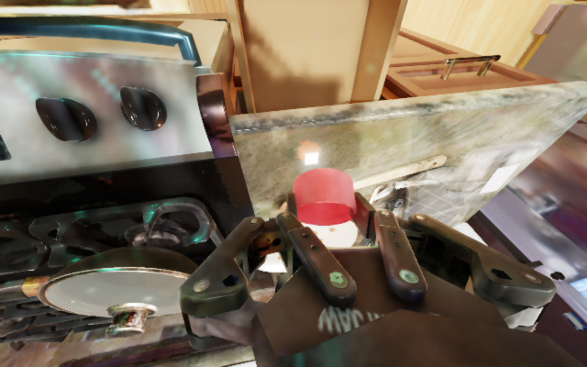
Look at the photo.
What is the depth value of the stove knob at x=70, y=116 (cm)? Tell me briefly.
About 21.3 cm.
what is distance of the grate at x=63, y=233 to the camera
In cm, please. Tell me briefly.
Around 25.0 cm.
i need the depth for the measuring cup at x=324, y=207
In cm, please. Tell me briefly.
Approximately 19.4 cm.
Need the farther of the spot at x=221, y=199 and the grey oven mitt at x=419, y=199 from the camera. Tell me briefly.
The grey oven mitt at x=419, y=199 is deeper.
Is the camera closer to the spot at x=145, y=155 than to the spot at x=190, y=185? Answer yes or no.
Yes.
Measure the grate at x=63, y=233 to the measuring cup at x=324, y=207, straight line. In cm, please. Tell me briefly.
It's about 32.5 cm.
